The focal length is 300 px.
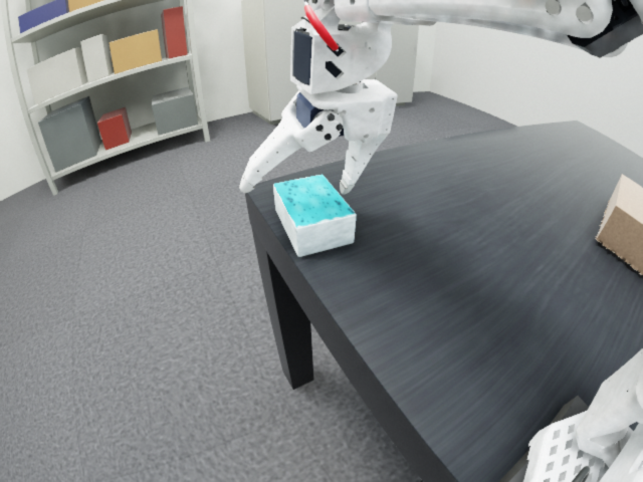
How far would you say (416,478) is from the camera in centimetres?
42.7

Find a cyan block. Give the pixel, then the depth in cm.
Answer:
[301,205], 24.2 cm

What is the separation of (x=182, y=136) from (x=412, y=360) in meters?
2.019

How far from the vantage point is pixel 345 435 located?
1.660 feet

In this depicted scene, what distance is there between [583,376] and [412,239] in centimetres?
18.2

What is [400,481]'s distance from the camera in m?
0.426

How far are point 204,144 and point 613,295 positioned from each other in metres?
1.832

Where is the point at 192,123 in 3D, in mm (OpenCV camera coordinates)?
(-747, -683, 1562)

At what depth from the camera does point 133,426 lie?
1.580 ft

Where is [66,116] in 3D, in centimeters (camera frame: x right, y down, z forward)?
(-137.8, -67.1, 114.0)

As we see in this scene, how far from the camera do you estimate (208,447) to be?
47.3cm

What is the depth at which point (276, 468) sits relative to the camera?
1.482 feet

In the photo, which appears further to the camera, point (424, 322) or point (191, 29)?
point (191, 29)

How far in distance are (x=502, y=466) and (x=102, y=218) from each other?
1.429 meters

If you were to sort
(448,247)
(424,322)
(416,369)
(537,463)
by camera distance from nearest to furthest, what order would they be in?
(537,463)
(416,369)
(424,322)
(448,247)

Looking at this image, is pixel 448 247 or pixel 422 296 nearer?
pixel 422 296

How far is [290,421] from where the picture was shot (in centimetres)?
52.9

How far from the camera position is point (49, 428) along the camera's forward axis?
1.379 feet
